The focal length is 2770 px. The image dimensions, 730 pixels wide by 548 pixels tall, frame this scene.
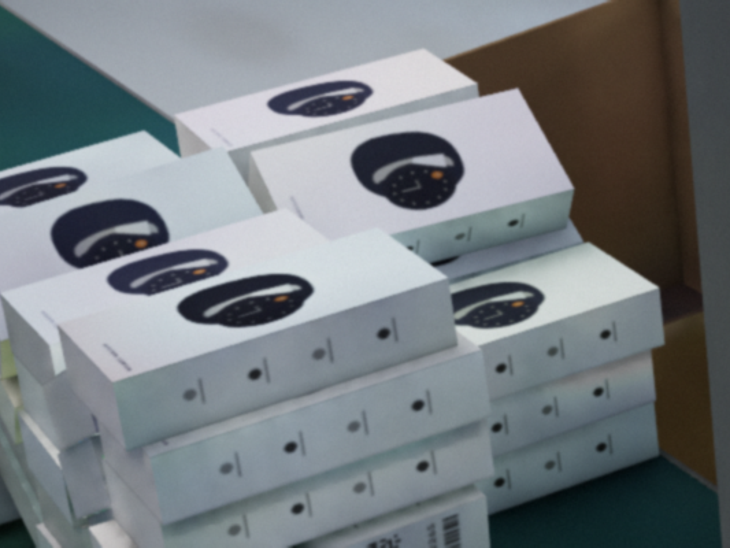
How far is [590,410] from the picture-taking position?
1488mm

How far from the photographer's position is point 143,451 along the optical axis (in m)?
1.202

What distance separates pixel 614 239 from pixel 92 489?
131.5cm

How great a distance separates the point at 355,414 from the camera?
122.9cm

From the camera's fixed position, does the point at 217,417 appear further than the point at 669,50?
No

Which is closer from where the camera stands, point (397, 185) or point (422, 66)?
point (397, 185)

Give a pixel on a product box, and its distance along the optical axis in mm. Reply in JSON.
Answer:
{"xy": [470, 266], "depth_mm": 1524}

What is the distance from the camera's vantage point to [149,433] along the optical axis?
1203mm

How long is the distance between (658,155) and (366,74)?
964mm

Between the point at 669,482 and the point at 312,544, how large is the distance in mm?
306

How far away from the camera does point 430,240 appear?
4.945 feet

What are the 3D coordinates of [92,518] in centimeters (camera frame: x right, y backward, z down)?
(-13.5, -137.5, 12.1)

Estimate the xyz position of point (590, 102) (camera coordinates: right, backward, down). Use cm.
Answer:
(20.5, -251.5, -15.6)

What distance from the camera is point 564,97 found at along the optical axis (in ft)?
8.206

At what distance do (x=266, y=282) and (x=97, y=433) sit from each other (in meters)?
0.107

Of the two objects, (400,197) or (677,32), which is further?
(677,32)

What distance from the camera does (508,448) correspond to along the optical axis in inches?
57.94

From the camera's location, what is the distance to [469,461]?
49.98 inches
